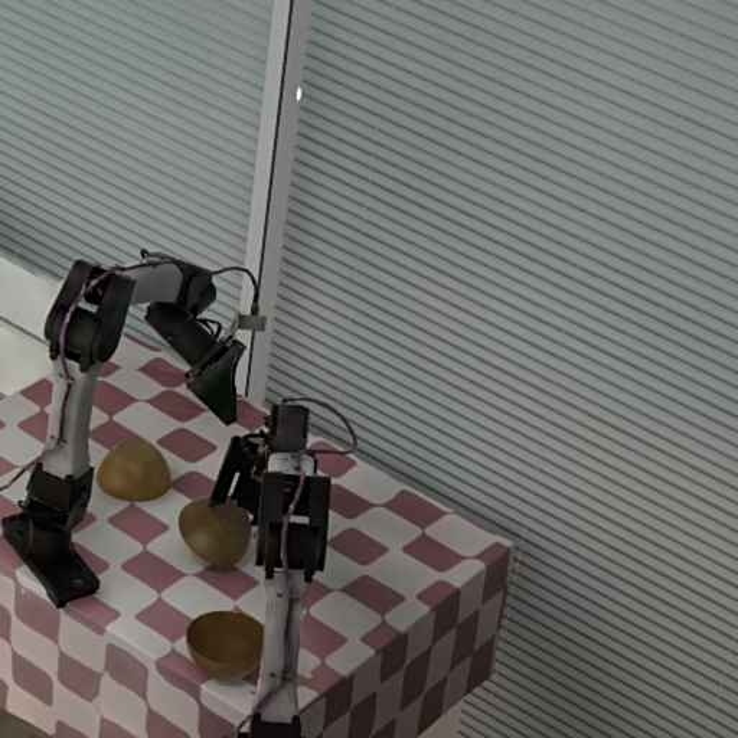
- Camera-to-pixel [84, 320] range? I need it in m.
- 3.58 metres.
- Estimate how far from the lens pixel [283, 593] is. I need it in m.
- 3.31 metres.
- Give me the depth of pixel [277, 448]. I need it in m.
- 3.56 metres.
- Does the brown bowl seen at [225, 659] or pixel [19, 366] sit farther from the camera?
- Pixel [19, 366].
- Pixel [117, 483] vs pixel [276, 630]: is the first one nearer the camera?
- No.
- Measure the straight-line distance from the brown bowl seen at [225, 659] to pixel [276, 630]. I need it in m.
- 0.37 metres.
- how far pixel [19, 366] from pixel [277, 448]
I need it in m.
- 0.98 metres.
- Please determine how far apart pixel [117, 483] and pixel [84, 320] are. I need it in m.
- 0.43 metres.
